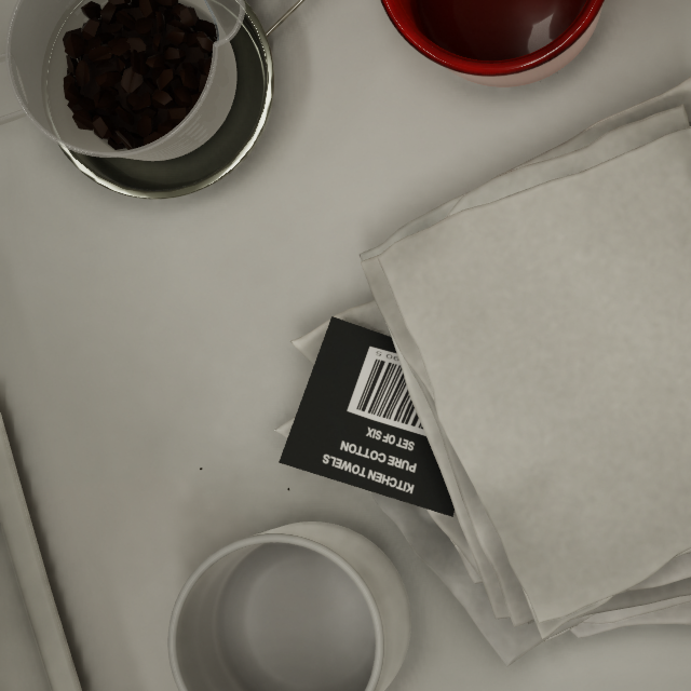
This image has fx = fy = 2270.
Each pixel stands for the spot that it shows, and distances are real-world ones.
straight-line distance the spot at pixel (690, 112) to the spot at pixel (235, 434) ... 0.23 m
measured depth of the spot at pixel (576, 267) ... 0.86 m
the spot at pixel (611, 492) depth value ... 0.84 m
the spot at pixel (555, 225) depth value ... 0.86 m
the spot at pixel (690, 112) z-depth ... 0.87 m
real distance the spot at pixel (105, 579) to the spot at pixel (611, 492) ... 0.23 m
depth at the spot at pixel (547, 121) ... 0.93 m
